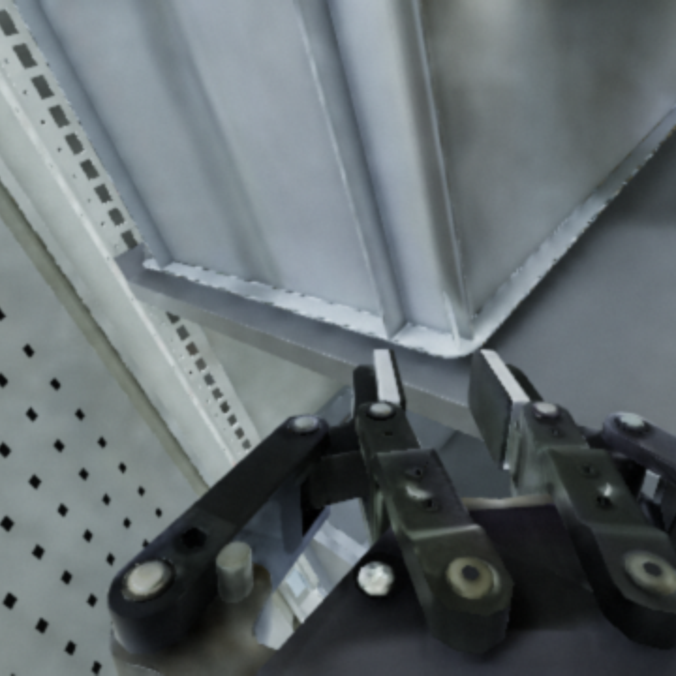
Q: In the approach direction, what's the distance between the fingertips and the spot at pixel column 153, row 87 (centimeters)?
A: 23.6 cm forward.
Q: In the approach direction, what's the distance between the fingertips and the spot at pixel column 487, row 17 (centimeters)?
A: 12.9 cm forward.
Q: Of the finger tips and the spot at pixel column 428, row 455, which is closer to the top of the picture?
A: The finger tips are nearer the top of the picture than the spot at pixel column 428, row 455.
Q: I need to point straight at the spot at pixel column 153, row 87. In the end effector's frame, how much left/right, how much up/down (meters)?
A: The gripper should go 0.155 m left and 0.104 m up.
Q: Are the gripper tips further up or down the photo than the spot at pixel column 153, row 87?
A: In the photo, the gripper tips appear further down.
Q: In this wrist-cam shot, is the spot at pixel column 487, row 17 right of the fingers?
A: yes
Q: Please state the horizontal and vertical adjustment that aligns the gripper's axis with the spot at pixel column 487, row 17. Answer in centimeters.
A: You'd move 4.3 cm right and 12.7 cm up.
